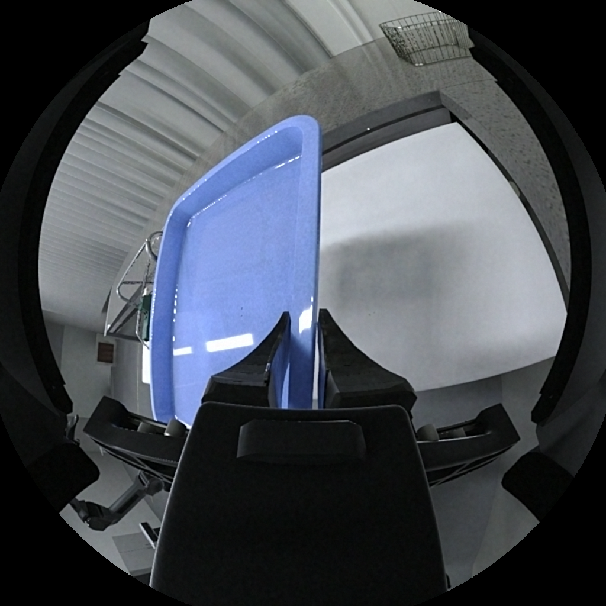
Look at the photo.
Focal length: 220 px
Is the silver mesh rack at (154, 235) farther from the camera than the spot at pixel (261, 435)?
Yes.
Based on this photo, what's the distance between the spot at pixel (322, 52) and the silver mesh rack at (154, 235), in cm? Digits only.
89.6
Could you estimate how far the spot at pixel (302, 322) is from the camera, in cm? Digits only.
10.1
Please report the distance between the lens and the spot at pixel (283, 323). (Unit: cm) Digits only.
10.9
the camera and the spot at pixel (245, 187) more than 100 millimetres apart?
Yes.
